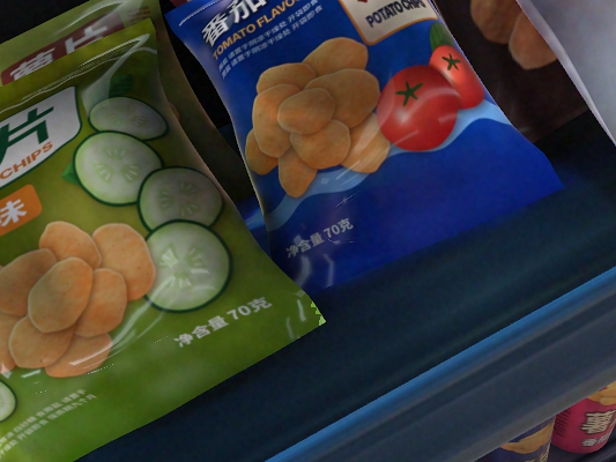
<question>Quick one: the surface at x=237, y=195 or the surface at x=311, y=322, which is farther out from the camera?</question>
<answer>The surface at x=237, y=195, it's more distant.</answer>
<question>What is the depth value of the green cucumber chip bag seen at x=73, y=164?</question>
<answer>Close to 6.4 inches.</answer>
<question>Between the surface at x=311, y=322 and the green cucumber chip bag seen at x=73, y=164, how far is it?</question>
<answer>About 5.2 inches, straight-line.</answer>
